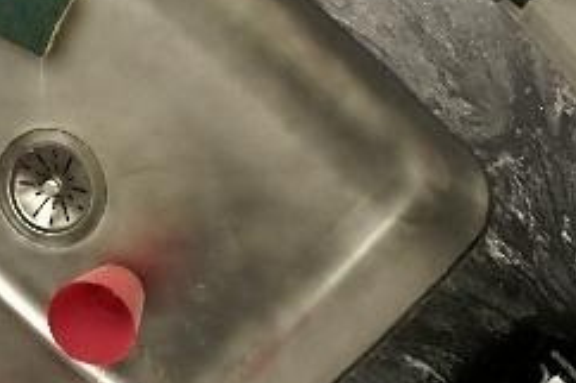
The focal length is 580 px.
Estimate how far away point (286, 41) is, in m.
0.503
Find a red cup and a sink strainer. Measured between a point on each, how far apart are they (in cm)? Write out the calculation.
Red cup: pixel (103, 296), depth ≈ 52.8 cm
Sink strainer: pixel (44, 189), depth ≈ 53.1 cm
Difference in the image plane ≈ 11.7 cm
Depth difference = 53.1 - 52.8 = 0.3 cm
Straight-line distance = √(difference in the image plane² + depth difference²) = √(11.7² + 0.3²) = 11.7 cm
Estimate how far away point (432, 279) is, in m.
0.389
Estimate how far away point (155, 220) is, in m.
0.523
